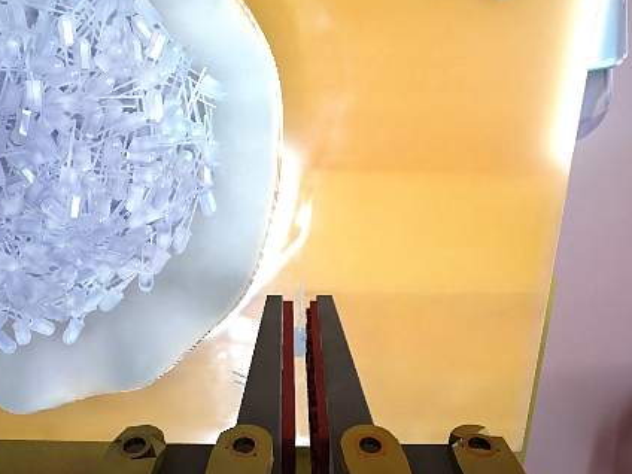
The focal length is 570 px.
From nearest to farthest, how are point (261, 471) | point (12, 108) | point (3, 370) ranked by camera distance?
point (261, 471), point (12, 108), point (3, 370)

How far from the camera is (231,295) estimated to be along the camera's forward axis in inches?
7.37

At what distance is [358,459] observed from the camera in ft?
0.34

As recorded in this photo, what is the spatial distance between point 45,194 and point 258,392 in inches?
3.74

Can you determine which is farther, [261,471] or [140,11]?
[140,11]

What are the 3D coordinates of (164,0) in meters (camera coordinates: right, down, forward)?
(-0.045, -0.069, 0.160)

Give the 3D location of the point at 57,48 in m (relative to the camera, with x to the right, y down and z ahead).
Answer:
(-0.075, -0.054, 0.156)

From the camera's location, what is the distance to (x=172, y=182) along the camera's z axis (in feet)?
0.59

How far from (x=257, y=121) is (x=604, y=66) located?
0.874 ft

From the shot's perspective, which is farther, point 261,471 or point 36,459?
point 36,459

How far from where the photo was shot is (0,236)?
171mm

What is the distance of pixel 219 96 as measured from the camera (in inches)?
6.48

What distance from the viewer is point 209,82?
0.16 meters

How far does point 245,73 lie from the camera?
16.5 cm

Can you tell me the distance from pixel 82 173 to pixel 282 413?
97 millimetres

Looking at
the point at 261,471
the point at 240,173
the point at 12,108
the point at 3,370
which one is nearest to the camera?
the point at 261,471

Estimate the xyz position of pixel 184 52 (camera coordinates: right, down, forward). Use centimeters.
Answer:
(-3.9, -5.4, 16.1)

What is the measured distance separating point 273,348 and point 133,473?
5.0cm

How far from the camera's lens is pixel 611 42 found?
33.5 cm

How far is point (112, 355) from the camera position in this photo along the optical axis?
0.20 metres

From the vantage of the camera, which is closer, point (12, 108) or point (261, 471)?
point (261, 471)

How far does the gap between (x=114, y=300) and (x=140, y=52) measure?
8.7 cm

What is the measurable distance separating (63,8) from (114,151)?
1.84 inches
